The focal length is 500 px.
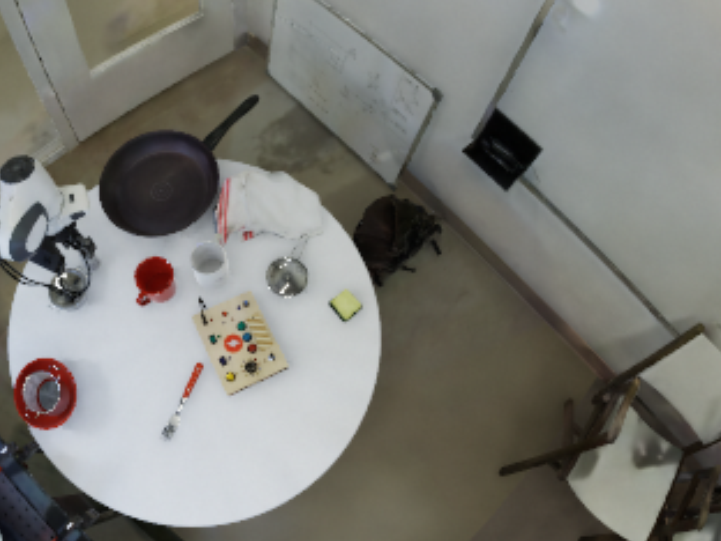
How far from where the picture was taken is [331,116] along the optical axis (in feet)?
7.089

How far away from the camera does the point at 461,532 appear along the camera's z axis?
1.669 meters

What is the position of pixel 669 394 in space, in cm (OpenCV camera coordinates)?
(106.6, 45.2, 146.5)

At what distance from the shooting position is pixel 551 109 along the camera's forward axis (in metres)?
1.332

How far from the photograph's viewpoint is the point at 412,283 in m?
2.018

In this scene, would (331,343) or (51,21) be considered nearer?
(331,343)

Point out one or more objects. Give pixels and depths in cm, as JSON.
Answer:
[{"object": "armchair", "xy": [627, 484], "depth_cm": 144.5}, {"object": "red bowl", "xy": [42, 421], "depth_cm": 91.0}, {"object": "white towel", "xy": [266, 211], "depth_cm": 119.6}, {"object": "wooden switch board toy", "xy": [257, 352], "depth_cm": 105.8}, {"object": "dark rucksack", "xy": [375, 234], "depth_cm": 167.1}, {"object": "whiteboard", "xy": [352, 93], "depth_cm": 196.3}]

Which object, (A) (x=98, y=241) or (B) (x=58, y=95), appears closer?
(A) (x=98, y=241)

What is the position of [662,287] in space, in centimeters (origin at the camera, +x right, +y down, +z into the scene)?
(98.6, 7.7, 142.2)

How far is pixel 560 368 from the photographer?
77.80 inches

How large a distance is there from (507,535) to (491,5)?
1844 mm

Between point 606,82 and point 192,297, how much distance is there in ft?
3.864

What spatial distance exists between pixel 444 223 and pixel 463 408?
0.798 metres

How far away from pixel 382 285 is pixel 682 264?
113.3 centimetres

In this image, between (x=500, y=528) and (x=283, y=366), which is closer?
(x=283, y=366)

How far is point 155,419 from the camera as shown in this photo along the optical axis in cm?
99.1

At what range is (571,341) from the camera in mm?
1995

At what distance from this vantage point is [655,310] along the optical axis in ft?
4.915
